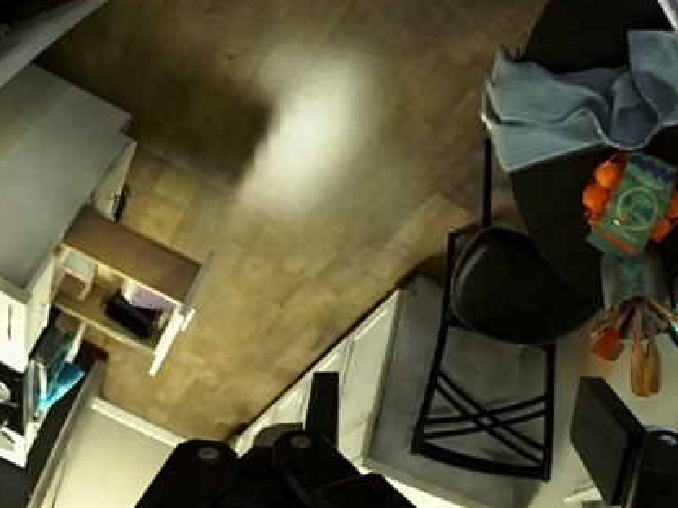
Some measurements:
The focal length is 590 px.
Question: Quick one: depth of the chair located at <528, 298> (m)? Digits only.
Answer: 1.64

Question: Which is farther out, the light blue towel located at <548, 129> or the spot at pixel <501, 222>?
Answer: spot at pixel <501, 222>

Question: distance camera the spot at pixel <473, 18>
Answer in m. Digits only.
Answer: 1.57

Question: I'm trying to tell which is farther from the camera, the spot at pixel <13, 345> or the spot at pixel <553, 196>.
Answer: spot at pixel <13, 345>

Question: which of the spot at pixel <595, 274> and the spot at pixel <18, 305> does the camera see from farther away
Answer: spot at pixel <18, 305>

Question: Distance of the spot at pixel <440, 12> from the lens (m)? Digits only.
Answer: 1.58

Question: Checking: how far is the spot at pixel <473, 18> from the chair located at <528, 298> (m)? Digits only.
Answer: 0.83

